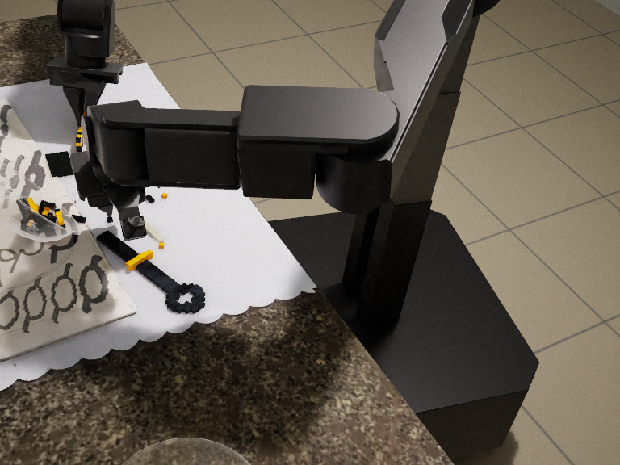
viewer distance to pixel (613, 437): 2.0 meters
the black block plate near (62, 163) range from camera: 1.2 meters
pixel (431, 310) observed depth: 1.9 meters
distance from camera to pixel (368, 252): 1.8 meters
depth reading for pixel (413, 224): 1.7 meters
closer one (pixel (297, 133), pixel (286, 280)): pixel (297, 133)
